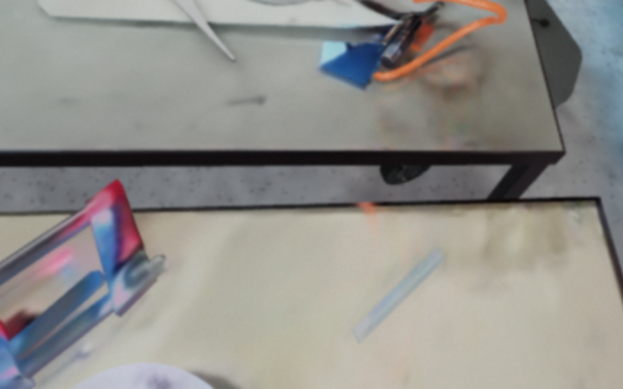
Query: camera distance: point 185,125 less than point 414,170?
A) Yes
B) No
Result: A
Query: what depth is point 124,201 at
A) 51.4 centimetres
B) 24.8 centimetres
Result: A
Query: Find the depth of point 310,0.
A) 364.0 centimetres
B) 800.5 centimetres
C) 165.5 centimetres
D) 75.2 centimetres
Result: D
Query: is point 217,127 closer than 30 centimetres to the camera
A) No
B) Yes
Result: A
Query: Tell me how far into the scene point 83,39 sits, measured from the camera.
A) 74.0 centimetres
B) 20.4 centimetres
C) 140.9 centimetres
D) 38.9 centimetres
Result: A
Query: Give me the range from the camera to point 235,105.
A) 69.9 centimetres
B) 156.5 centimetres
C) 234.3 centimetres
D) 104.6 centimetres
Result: A
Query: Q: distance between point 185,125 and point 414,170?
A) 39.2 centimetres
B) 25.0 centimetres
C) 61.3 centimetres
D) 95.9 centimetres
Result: D
